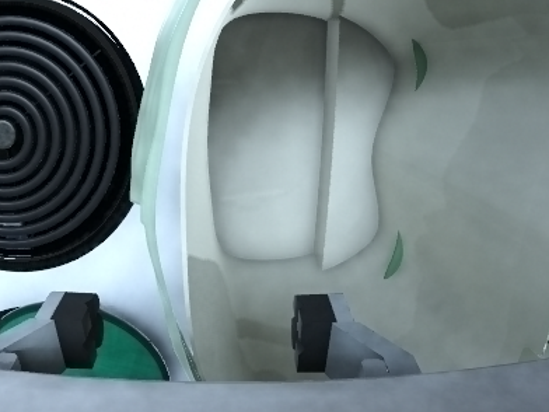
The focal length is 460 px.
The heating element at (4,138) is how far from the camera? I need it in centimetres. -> 31.8 cm
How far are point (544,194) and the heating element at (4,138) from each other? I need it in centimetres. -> 36.8 cm
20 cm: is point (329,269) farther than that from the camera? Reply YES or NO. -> YES
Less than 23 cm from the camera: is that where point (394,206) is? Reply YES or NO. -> NO
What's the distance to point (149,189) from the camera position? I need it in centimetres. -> 19.7 cm
